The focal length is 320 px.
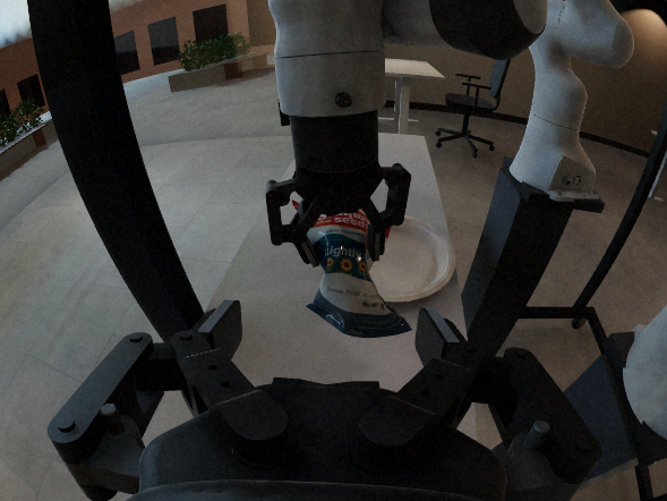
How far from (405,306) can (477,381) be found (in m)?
0.362

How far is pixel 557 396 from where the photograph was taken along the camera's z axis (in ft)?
0.230

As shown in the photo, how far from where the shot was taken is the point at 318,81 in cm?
19.9

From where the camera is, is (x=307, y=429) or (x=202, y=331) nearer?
(x=307, y=429)

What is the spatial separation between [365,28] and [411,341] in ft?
1.192

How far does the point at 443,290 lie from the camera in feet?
1.550

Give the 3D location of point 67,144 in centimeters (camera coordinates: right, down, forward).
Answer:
(-31.7, -12.7, 27.0)

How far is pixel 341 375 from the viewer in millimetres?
371

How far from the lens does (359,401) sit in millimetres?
77

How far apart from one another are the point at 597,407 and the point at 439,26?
1.426 feet

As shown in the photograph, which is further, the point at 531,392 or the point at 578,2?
the point at 578,2

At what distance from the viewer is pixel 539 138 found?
0.499 metres

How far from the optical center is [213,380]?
0.072 meters

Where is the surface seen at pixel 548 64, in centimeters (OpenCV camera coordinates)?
(39.1, -34.3, 41.7)

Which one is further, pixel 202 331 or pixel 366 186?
pixel 366 186

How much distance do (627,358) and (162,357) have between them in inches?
17.13

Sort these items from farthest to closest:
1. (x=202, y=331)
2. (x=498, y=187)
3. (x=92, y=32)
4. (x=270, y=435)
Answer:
(x=498, y=187) > (x=92, y=32) > (x=202, y=331) > (x=270, y=435)

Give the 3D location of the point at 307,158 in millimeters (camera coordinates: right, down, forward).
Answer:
(-21, -74, 248)

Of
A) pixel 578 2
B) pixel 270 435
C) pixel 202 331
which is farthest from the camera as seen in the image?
pixel 578 2

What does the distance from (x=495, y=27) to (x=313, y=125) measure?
5.85 inches

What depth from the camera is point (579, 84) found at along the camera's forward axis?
0.404 m

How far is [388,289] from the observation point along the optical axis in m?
0.478

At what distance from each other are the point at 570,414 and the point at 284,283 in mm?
456
